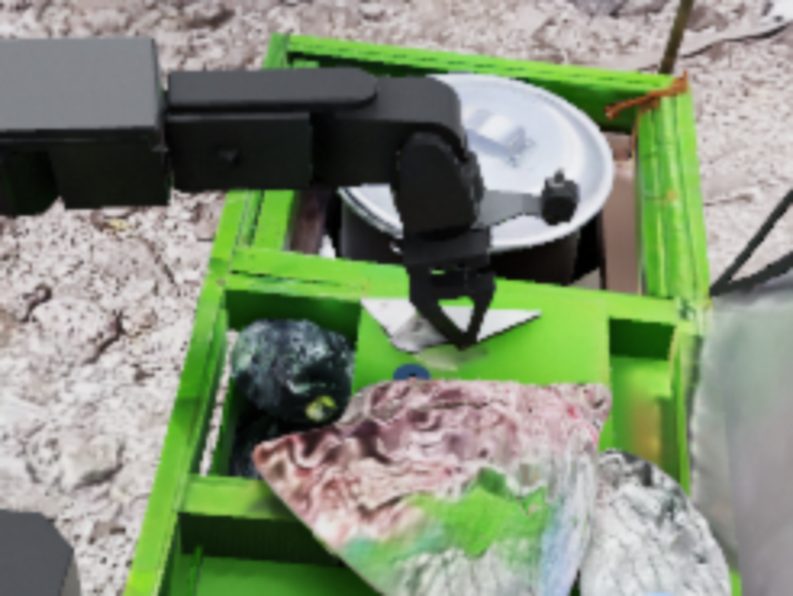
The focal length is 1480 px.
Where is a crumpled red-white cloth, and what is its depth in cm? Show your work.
Pixel: (414, 478)
Edges: (287, 509), (592, 509)
Size in pixels = 592 - 287 = 305 px
Real size ≈ 22.2 cm
Depth = focal length * real size / size in pixels = 1480 * 22.2 / 305 = 107.7 cm
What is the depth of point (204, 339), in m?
1.232
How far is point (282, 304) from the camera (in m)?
1.286
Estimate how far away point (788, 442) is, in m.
1.154
